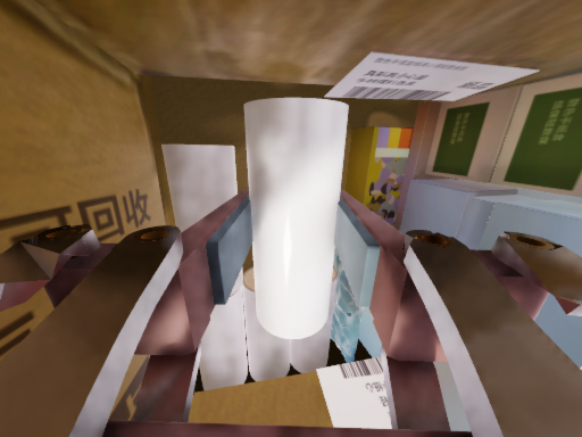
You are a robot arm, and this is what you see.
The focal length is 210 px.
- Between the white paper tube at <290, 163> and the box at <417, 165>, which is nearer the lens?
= white paper tube
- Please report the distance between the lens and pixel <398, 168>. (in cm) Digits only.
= 15.4
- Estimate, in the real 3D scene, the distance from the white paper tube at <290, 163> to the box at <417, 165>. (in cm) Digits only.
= 12.1
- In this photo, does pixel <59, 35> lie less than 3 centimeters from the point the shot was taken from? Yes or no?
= No.
